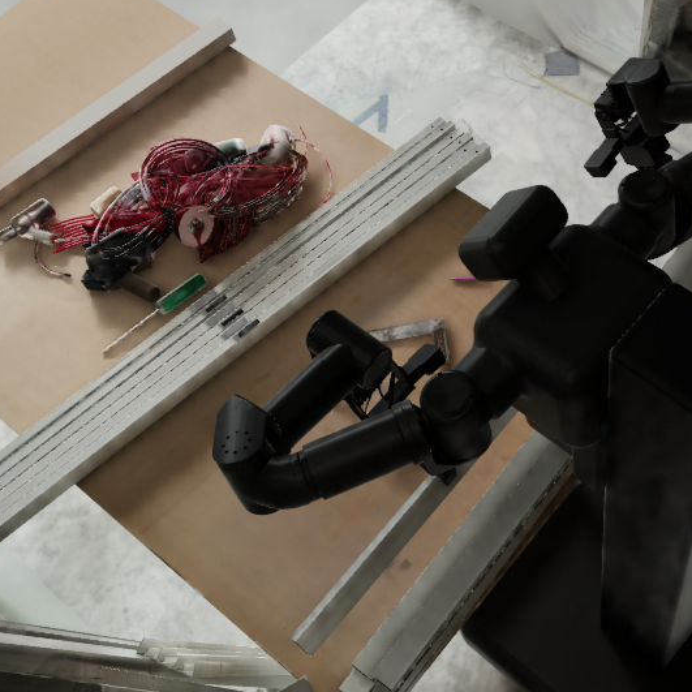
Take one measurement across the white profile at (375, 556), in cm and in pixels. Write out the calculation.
Actual size: about 36.0 cm
Edge pixels: (300, 647), (441, 479)
Apparent size = sqrt((441 - 300)^2 + (647 - 479)^2) = 219 px
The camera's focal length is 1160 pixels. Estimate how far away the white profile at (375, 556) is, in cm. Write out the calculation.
Distance from the camera = focal length * actual size / apparent size = 1160 * 36.0 / 219 = 190.7 cm
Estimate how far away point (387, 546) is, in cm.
196.5
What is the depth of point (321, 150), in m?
2.567
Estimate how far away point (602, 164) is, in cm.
212.6
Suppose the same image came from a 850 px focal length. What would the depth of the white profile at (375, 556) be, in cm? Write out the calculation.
Distance from the camera = focal length * actual size / apparent size = 850 * 36.0 / 219 = 139.7 cm
